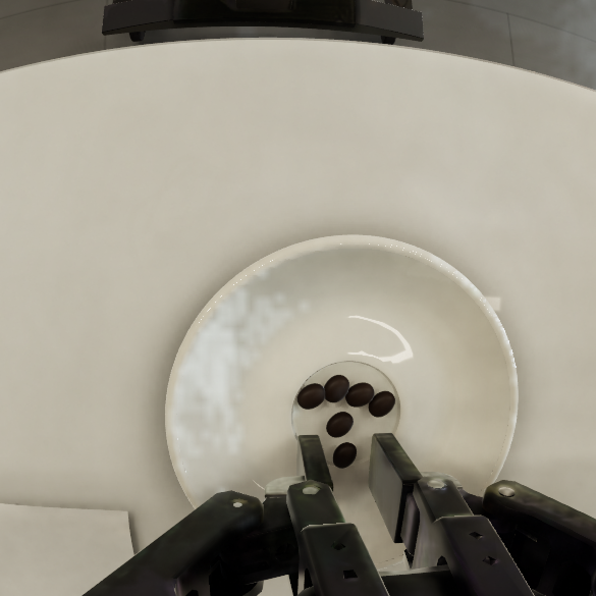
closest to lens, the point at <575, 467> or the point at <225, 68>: The point at <225, 68>.
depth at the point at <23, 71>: 142 mm.
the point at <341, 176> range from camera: 157 mm.
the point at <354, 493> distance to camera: 165 mm.
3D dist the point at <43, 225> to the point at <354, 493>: 147 mm.
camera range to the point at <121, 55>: 145 mm.
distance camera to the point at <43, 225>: 149 mm.
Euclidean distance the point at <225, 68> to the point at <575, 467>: 208 mm.
